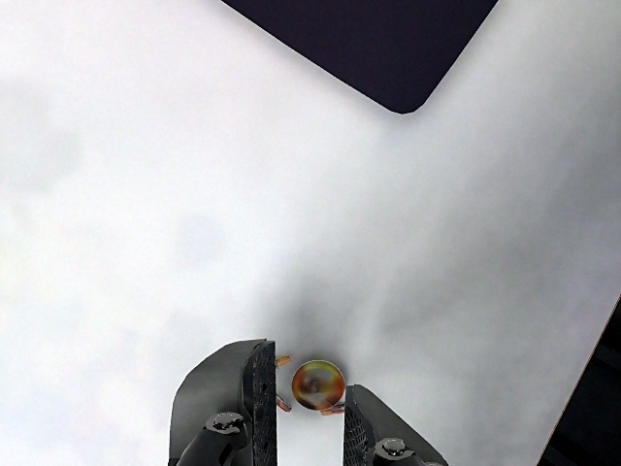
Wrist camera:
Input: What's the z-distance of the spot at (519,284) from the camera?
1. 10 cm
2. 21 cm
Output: 2
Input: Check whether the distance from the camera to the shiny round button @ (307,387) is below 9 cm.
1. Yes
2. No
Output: 2
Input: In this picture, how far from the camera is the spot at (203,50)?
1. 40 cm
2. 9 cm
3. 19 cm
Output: 3
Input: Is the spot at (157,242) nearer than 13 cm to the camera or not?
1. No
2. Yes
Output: 1
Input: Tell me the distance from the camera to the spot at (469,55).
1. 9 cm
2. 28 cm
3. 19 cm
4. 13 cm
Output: 3
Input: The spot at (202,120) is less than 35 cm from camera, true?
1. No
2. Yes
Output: 2
